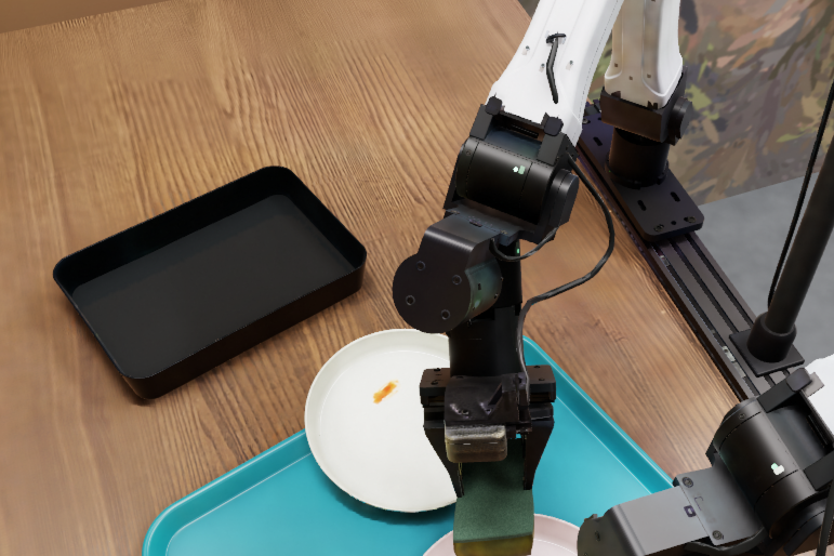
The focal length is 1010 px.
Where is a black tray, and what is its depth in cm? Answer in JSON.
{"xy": [180, 303], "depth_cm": 101.5}
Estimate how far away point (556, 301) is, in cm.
104.0
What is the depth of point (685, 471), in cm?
91.7
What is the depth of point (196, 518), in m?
0.87
